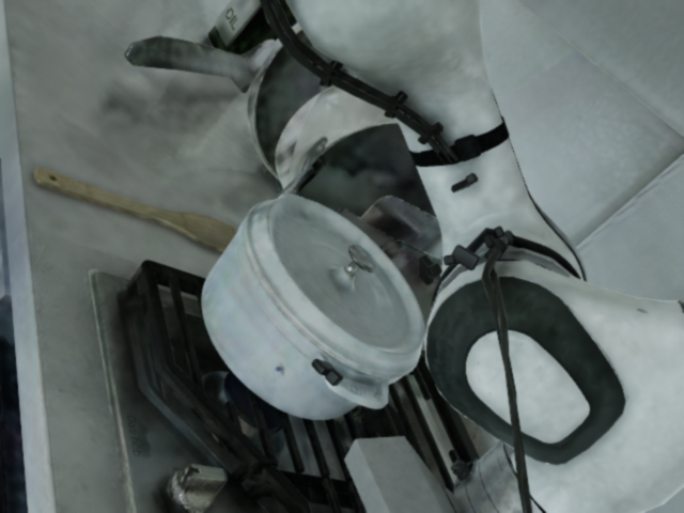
If I'm looking through this camera, how far away is the cookware seen at (330, 282)? [metres] A rough figure will do. around 0.91 m
If I'm looking through this camera, how far away is the hob grate seen at (174, 374)? [metres] A rough figure will do. around 0.83 m
If I'm looking through this camera, how far away is the hob knob seen at (184, 490)? [metres] A rough figure will do. around 0.75 m
If I'm looking through this camera, how far away is the point at (355, 166)? [metres] A rough figure will do. around 1.36 m
If I'm looking through this camera, how far away is the wooden spatula seen at (215, 229)? [metres] A rough figure will do. around 1.14 m
If I'm looking through this camera, how far away is the light blue lidded pot seen at (241, 300)? [metres] A rough figure will do. around 0.86 m
How far is it from the point at (93, 233) over to the cookware seen at (330, 282)? [metres] A rough figure will do. around 0.28 m
What's the camera depth reading for the point at (185, 186)? [metres] A rough figure will do. around 1.18 m
